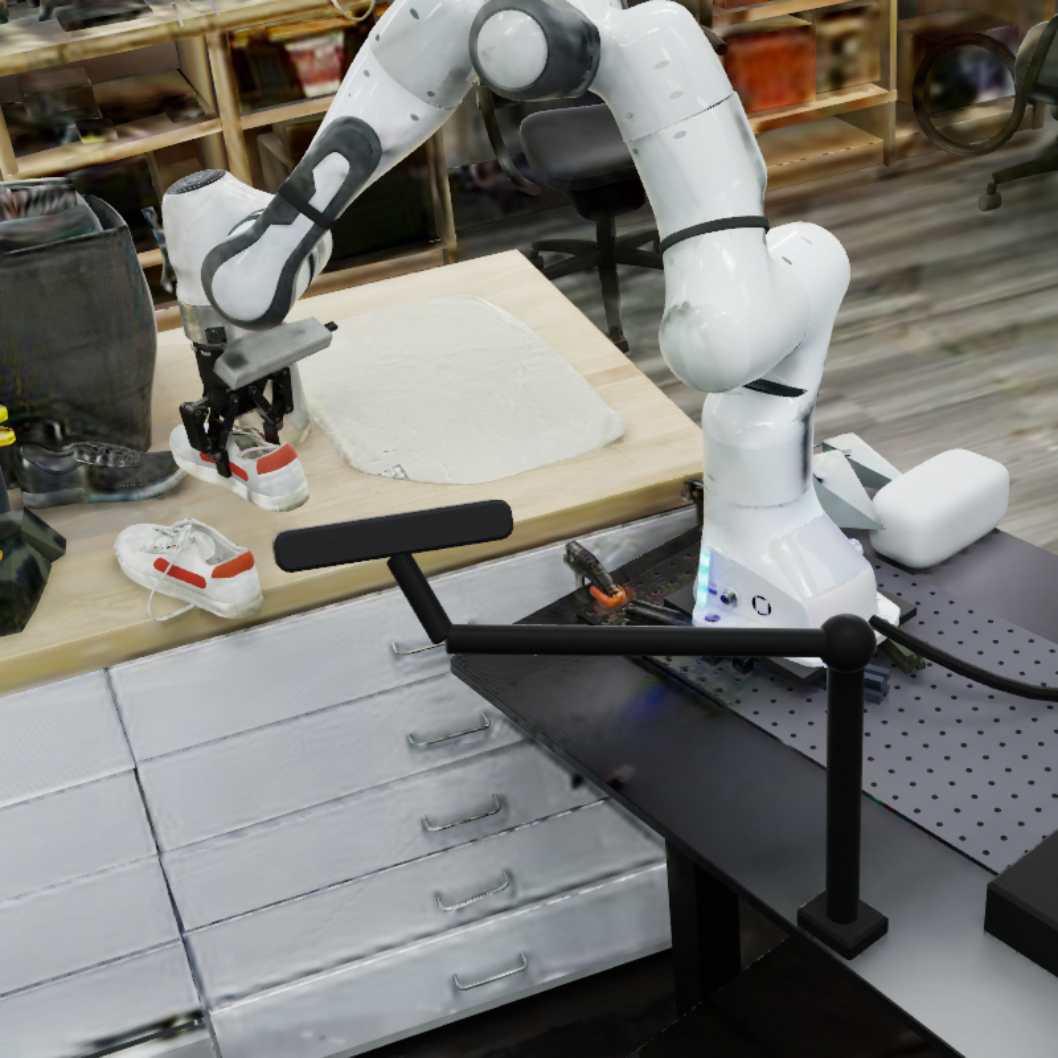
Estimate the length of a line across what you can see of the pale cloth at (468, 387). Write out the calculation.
Real size ≈ 36.9 cm
Edges: (318, 425), (568, 362)
Size in the image = √((568 - 318)² + (425 - 362)²) = 258 px
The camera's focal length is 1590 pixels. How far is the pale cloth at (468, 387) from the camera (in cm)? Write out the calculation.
Distance from the camera = focal length × real size / size in the image = 1590 × 36.9 / 258 = 227.4 cm
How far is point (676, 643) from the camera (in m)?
1.16
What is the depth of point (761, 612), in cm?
162.4
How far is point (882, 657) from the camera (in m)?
1.64
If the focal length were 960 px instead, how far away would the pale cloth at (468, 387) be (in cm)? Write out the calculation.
Distance from the camera = focal length × real size / size in the image = 960 × 36.9 / 258 = 137.3 cm
